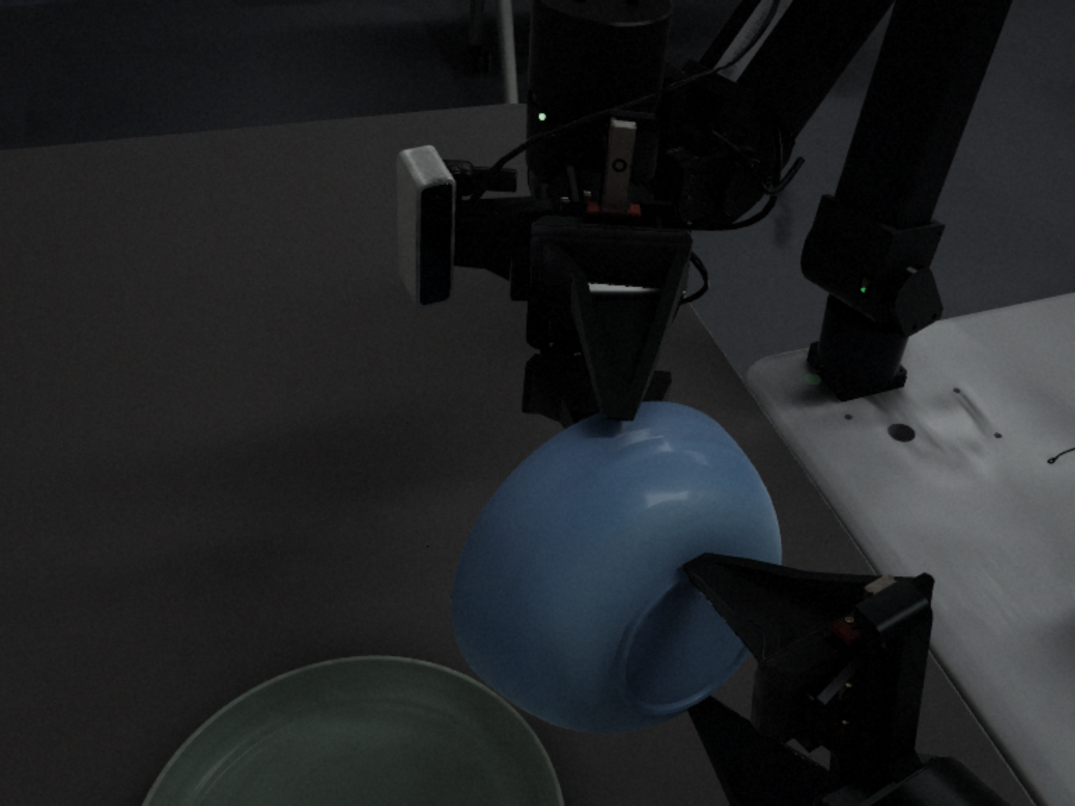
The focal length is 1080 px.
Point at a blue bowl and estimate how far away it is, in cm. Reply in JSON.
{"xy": [577, 645], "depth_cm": 35.9}
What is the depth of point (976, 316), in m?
0.872
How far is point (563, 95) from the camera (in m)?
0.464
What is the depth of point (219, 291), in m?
0.851
